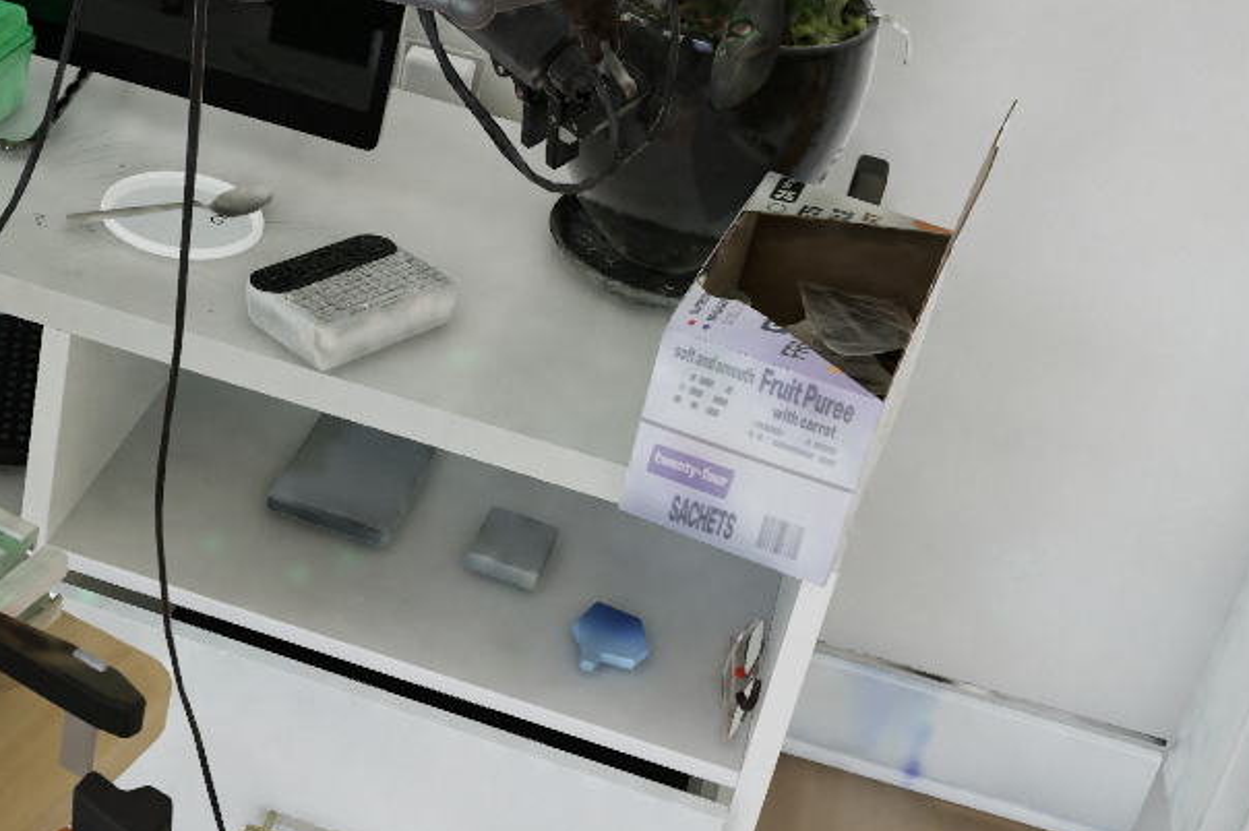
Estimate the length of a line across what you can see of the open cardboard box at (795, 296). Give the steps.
Real span ≈ 15.2 cm
Edge pixels: (707, 262), (922, 345)
Span in pixels = √((922 - 707)² + (345 - 262)²) = 230 px
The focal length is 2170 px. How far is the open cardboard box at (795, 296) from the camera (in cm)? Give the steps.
Depth = focal length · real span / span in pixels = 2170 · 15.2 / 230 = 143.4 cm
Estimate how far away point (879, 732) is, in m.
2.091
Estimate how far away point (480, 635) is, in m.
1.572
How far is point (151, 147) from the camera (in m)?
1.692
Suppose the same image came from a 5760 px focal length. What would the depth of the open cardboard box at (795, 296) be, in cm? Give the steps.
Depth = focal length · real span / span in pixels = 5760 · 15.2 / 230 = 380.7 cm
